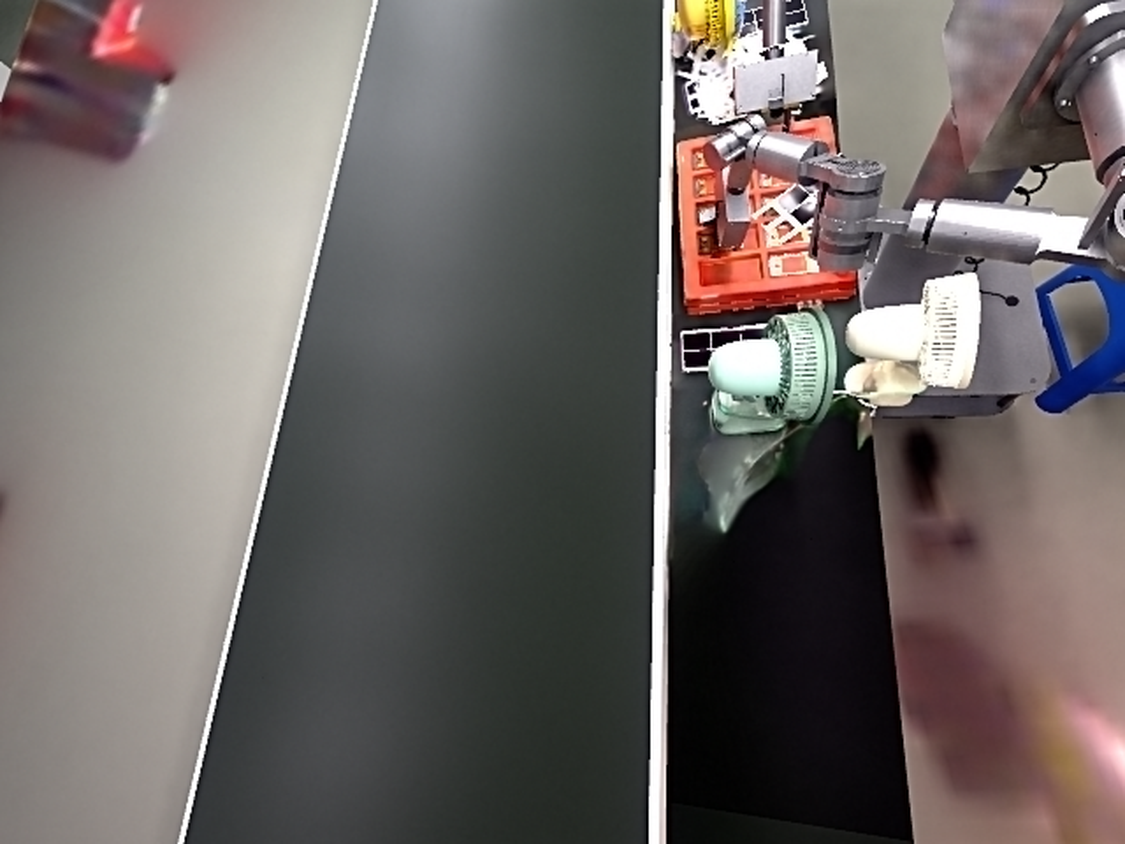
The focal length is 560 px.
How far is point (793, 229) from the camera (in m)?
1.184
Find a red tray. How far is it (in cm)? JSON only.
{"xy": [705, 280], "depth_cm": 120.0}
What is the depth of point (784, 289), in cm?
113.3
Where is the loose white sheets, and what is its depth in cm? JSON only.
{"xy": [718, 104], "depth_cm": 137.2}
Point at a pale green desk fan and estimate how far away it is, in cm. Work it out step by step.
Pixel: (786, 368)
Edge pixels: (710, 378), (836, 362)
Span in the image = √((836 - 710)² + (378 - 362)²) = 127 px
True span ≈ 19.2 cm
Depth = focal length · true span / span in the image = 560 · 19.2 / 127 = 84.7 cm
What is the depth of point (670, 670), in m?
1.022
